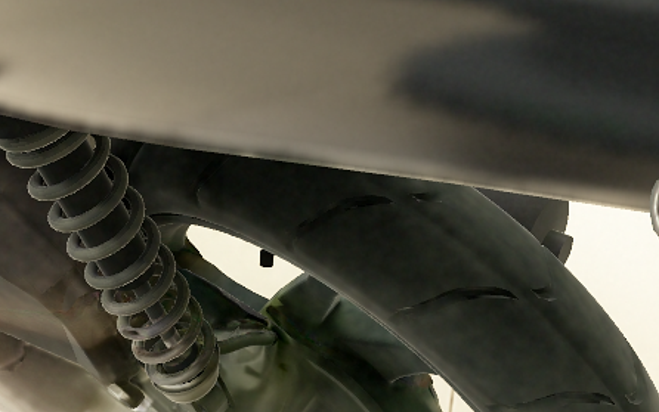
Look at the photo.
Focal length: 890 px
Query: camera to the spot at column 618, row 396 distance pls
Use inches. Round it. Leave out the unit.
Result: 18
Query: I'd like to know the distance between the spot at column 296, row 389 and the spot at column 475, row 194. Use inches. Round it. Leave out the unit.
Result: 8
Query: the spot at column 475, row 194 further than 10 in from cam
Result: Yes.
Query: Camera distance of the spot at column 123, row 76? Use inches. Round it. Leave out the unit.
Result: 11
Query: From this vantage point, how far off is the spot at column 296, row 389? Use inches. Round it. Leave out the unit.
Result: 23
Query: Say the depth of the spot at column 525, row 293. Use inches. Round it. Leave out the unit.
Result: 18
